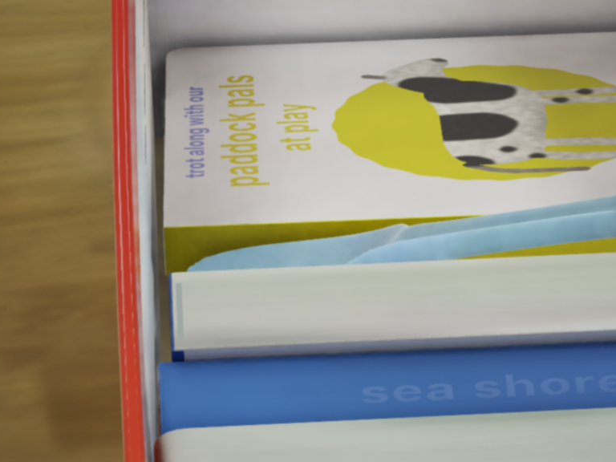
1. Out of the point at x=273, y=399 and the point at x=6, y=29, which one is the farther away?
The point at x=6, y=29, I'd say.
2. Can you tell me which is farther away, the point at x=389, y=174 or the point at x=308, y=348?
The point at x=389, y=174, I'd say.
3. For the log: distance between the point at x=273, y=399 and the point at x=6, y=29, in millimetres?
~278 mm
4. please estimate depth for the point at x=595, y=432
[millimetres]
437 mm, roughly.
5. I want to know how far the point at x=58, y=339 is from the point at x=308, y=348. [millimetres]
Just about 170 mm.
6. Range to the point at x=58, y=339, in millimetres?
Close to 612 mm.
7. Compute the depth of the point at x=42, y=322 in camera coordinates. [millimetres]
I'd estimate 617 mm.
